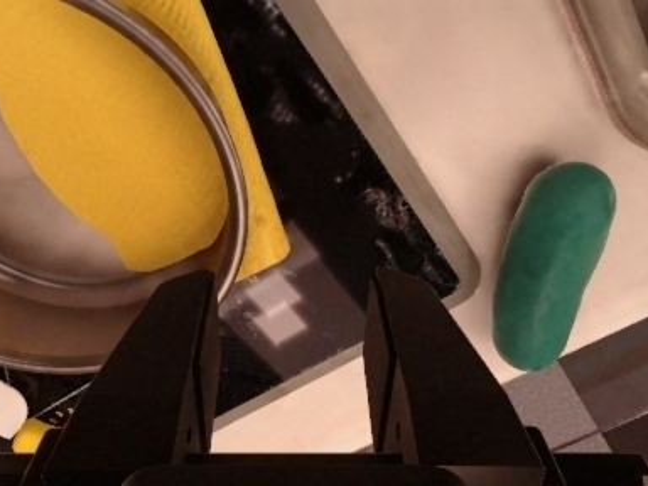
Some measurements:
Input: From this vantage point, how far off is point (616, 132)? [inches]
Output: 6.3 in
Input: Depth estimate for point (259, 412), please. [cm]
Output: 21.1 cm
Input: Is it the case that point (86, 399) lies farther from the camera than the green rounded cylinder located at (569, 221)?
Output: No
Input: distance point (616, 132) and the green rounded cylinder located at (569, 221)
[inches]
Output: 1.4 in
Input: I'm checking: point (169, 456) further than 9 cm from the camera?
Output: No
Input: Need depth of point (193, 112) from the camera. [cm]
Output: 13.4 cm
